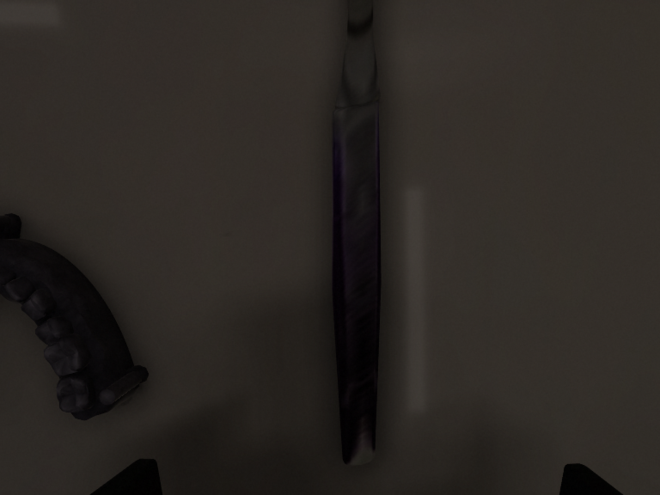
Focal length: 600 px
- How far off is the toothbrush seen at x=357, y=367 from the spot at pixel x=91, y=290? Tell me briefly.
- Just about 8.8cm.
- Give me the direct distance from the spot at pixel x=339, y=310 to the spot at pixel x=343, y=159. Tell me briefly.
- Best guess: 4.6cm.
- Next, the distance between the spot at pixel x=357, y=97 and the spot at pixel x=347, y=167. Tell me briefly.
- Looks like 2.1cm.
- How far from the camera would you say the toothbrush seen at x=357, y=367 is? Tell me briefly.
- Looks like 18.6cm.
- depth from camera for the spot at pixel x=357, y=97
Tell me briefly.
- Somewhere near 18.2cm.
- Tell me the distance from the viewpoint to the spot at pixel x=347, y=167. Tell me briefly.
- Looks like 18.2cm.
